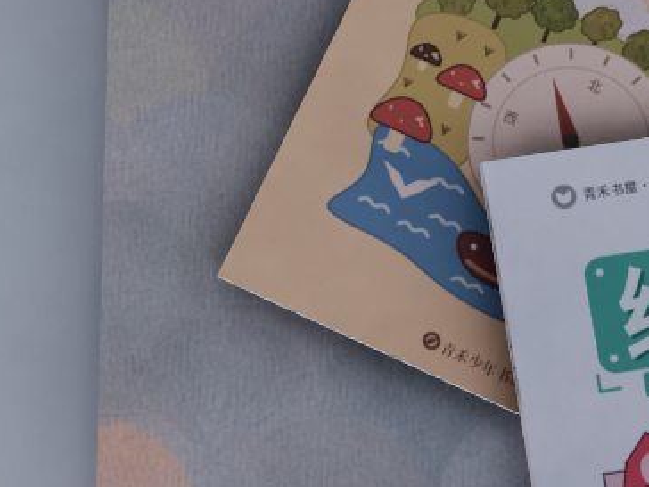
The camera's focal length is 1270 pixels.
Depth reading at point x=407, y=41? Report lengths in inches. 15.7in
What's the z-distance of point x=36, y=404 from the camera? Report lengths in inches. 15.9in
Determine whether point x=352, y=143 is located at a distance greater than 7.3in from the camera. yes
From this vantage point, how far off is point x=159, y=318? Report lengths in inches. 15.9in
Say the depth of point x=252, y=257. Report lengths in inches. 15.2in
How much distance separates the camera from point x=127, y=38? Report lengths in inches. 16.4in
